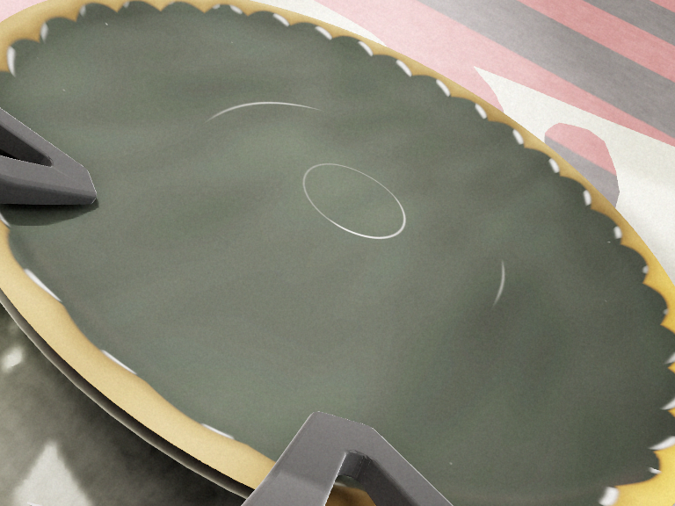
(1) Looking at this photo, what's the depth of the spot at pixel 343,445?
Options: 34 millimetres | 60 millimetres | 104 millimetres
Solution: 104 millimetres
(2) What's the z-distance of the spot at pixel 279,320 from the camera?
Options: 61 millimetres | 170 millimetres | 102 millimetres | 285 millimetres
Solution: 170 millimetres
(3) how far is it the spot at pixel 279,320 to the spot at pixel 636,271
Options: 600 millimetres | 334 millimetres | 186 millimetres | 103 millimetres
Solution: 186 millimetres
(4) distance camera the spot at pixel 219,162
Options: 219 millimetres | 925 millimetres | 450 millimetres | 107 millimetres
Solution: 219 millimetres
